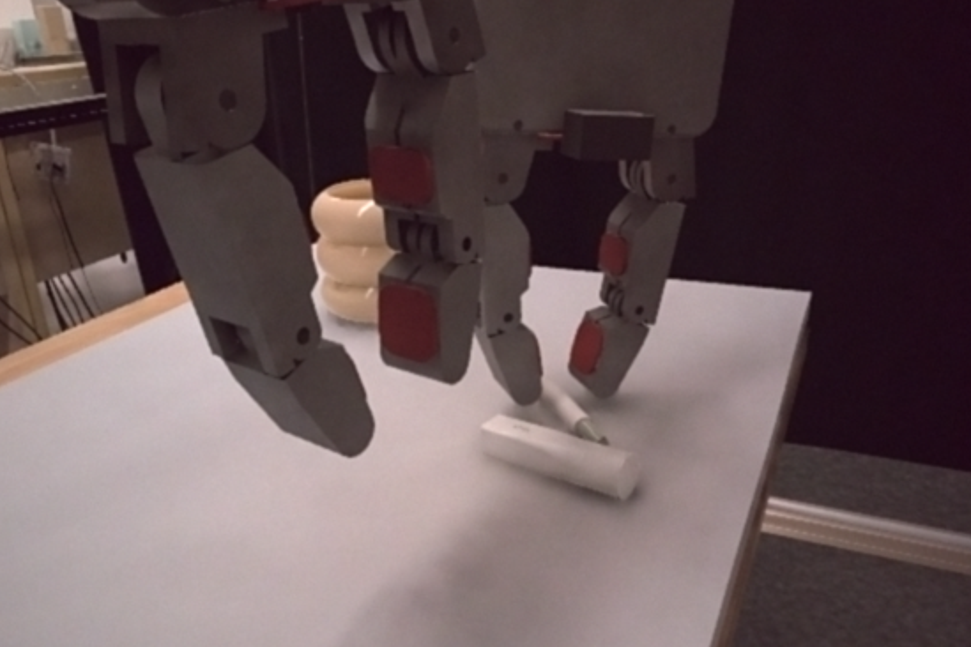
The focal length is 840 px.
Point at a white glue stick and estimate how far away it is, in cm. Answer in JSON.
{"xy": [561, 464], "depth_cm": 43.7}
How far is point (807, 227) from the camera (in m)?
1.515
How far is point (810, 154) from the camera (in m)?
1.467
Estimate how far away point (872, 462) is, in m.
1.621
